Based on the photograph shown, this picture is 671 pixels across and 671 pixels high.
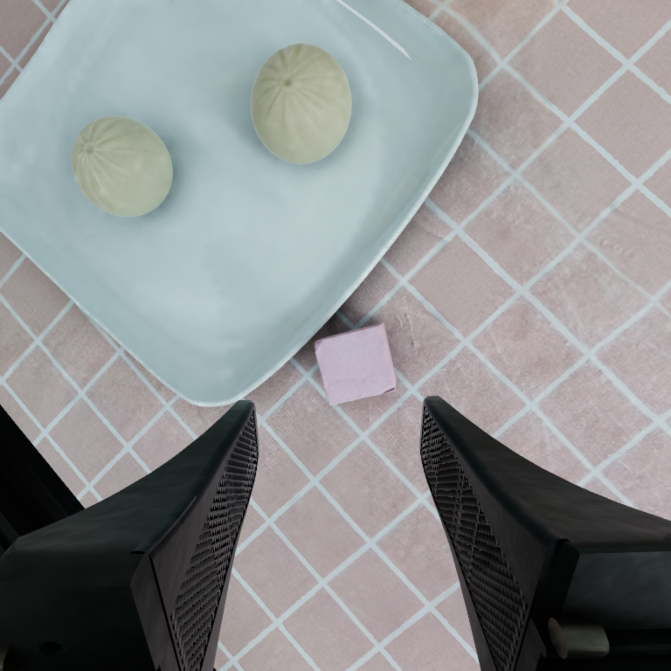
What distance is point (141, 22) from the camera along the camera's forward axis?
8.77 inches

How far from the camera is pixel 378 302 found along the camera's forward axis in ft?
0.69

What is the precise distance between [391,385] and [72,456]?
0.722 feet

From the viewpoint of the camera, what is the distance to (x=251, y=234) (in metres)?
0.21

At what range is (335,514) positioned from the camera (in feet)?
0.71

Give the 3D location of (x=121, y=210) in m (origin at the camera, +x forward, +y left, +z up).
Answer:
(0.202, 0.117, 0.068)

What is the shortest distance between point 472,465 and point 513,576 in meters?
0.02

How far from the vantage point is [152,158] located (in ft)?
0.64

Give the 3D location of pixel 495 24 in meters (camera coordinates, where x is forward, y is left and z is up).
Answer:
(0.200, -0.087, 0.168)

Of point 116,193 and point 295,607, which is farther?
point 295,607

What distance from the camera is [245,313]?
0.705 feet

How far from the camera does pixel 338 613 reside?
0.717 ft

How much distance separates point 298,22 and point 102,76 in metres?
0.13

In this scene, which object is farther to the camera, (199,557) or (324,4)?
(324,4)

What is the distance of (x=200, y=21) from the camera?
21.7cm

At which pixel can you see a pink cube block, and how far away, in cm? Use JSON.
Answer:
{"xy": [362, 361], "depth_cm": 17.8}

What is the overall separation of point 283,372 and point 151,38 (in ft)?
0.71

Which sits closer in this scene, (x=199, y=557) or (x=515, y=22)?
(x=199, y=557)
